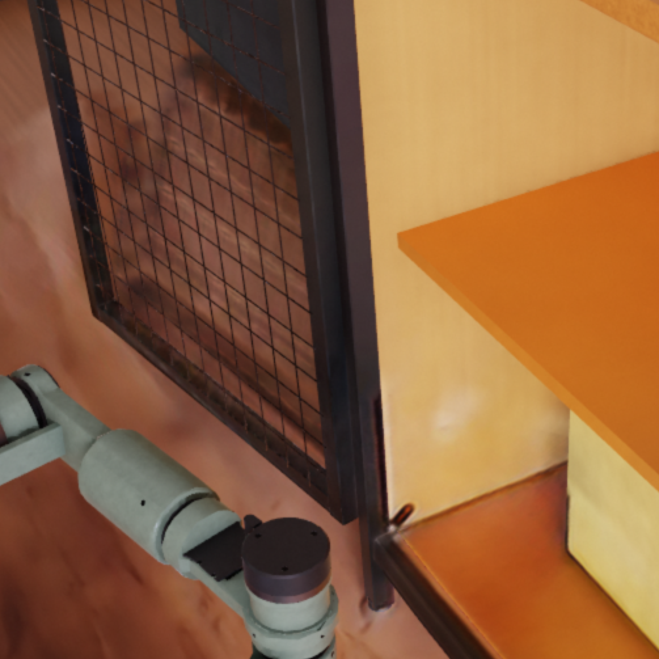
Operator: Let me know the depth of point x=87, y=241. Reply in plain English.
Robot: Point x=87, y=241 appears at a camera distance of 1.7 m.
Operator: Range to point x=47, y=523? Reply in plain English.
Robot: In camera coordinates, point x=47, y=523 has a depth of 1.7 m.
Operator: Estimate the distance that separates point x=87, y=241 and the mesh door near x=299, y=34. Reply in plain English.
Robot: The estimated distance from the mesh door near x=299, y=34 to point x=87, y=241 is 0.6 m.
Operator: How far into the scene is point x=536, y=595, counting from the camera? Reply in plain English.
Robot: The picture puts point x=536, y=595 at a depth of 1.3 m.
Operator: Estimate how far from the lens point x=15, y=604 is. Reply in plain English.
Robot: From where the picture was taken, point x=15, y=604 is about 1.5 m away.
